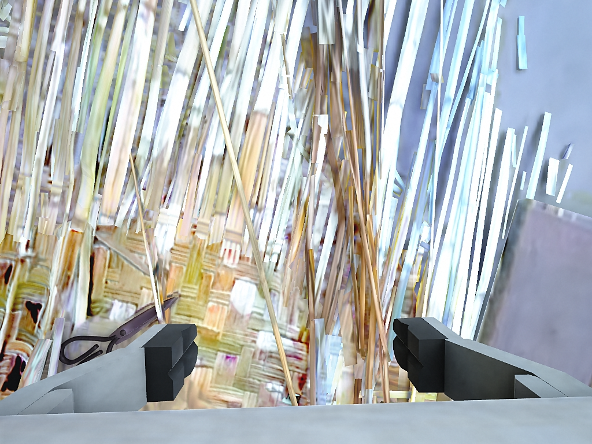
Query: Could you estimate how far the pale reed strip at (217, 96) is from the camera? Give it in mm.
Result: 277mm
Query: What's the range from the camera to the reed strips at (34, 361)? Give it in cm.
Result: 28.2cm
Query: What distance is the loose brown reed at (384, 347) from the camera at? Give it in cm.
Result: 26.5cm
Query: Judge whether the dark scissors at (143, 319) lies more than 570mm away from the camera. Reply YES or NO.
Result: NO
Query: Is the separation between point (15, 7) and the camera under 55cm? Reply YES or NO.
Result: YES
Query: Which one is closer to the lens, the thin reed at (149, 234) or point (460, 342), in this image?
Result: Point (460, 342)
